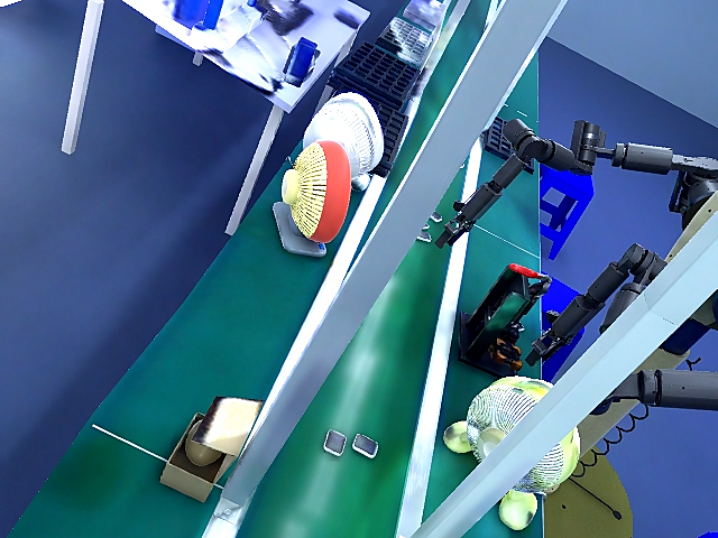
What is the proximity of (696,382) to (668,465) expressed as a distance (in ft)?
6.21

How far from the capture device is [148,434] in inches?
44.30

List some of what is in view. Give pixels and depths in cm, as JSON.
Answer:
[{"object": "coral desk fan", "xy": [328, 202], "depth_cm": 155.3}, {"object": "brown container", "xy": [198, 445], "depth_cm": 108.4}, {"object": "black press fixture", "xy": [496, 341], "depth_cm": 168.8}]

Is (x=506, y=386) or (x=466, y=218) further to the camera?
(x=466, y=218)

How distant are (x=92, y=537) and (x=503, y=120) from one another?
2.47m

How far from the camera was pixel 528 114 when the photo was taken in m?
3.24

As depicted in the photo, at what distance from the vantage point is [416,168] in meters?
0.69

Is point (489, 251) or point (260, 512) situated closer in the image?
point (260, 512)

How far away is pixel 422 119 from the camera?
8.684 feet

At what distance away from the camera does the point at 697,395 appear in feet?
4.09

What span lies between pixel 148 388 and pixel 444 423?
619 millimetres

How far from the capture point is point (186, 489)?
3.495 feet

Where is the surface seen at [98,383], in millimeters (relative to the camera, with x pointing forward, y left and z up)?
(2030, 788, -348)

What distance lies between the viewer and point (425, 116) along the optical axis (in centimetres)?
268.7

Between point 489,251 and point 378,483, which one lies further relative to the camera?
point 489,251

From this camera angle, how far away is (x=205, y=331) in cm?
134.9

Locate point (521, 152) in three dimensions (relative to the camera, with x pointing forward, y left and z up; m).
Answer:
(1.689, -0.408, 0.292)

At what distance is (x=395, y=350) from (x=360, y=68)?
1404mm
